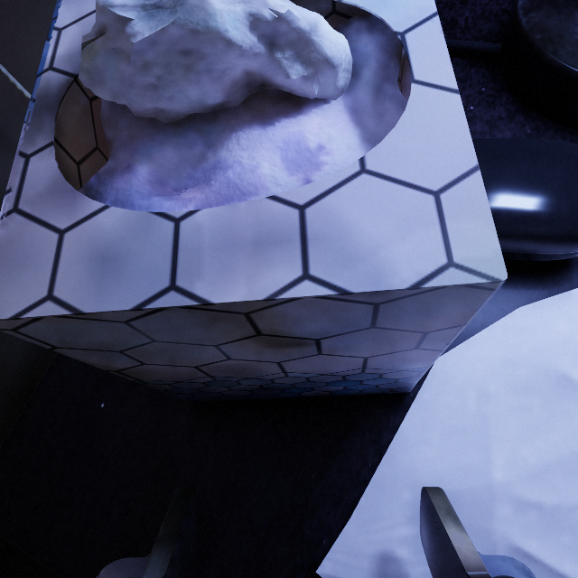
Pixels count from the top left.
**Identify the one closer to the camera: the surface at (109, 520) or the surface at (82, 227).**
the surface at (82, 227)

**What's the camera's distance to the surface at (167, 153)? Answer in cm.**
11.6 cm

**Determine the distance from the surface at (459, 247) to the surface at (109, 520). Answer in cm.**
19.6 cm

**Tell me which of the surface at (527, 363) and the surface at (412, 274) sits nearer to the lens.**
the surface at (412, 274)

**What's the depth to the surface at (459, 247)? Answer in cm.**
8.0 cm

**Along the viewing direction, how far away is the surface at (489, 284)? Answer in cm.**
7.8 cm

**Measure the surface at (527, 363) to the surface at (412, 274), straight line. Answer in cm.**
13.6 cm

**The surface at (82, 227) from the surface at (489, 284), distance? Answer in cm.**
8.6 cm

